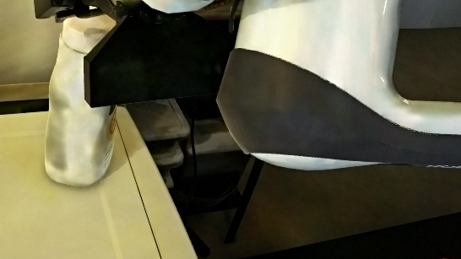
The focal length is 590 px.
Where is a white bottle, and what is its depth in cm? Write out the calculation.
Pixel: (73, 127)
Opposite edges: (49, 106), (116, 111)
Size in the image = √((116 - 49)² + (111 - 106)²) = 67 px
Actual size ≈ 8.5 cm
Depth = focal length · actual size / size in the image = 590 · 8.5 / 67 = 74.9 cm
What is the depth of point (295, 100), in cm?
31.6
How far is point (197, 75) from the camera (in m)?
0.45
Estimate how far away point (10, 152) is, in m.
0.80
